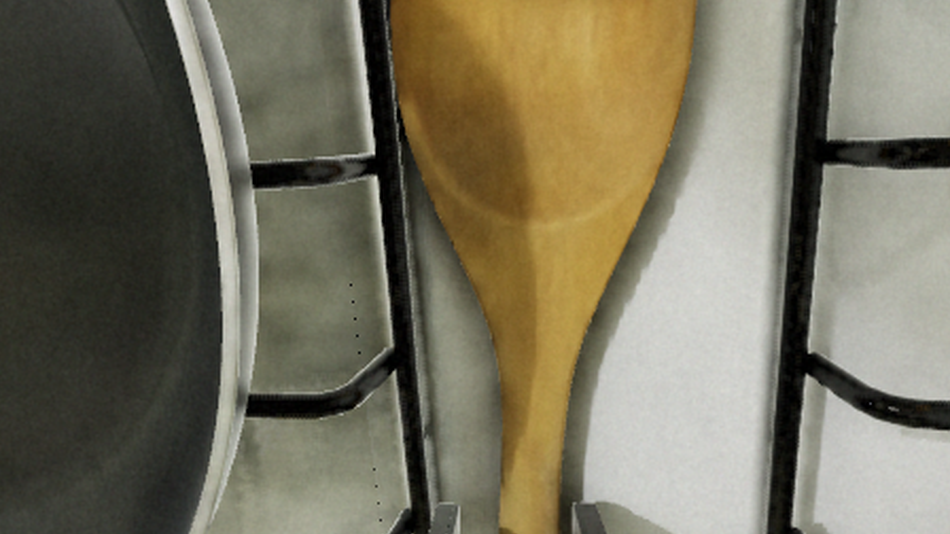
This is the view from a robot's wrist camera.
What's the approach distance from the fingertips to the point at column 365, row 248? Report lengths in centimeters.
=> 1.7 centimeters
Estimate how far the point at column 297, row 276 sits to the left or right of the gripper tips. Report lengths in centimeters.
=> 7.6 centimeters left
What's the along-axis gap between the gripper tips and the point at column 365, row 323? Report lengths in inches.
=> 1.0 inches
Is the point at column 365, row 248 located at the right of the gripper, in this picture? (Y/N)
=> N
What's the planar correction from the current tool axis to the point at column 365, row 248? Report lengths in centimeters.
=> 5.1 centimeters left, 8.6 centimeters up
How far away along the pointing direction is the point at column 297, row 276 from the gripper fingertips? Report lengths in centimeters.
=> 2.3 centimeters
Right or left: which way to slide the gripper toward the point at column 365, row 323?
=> left
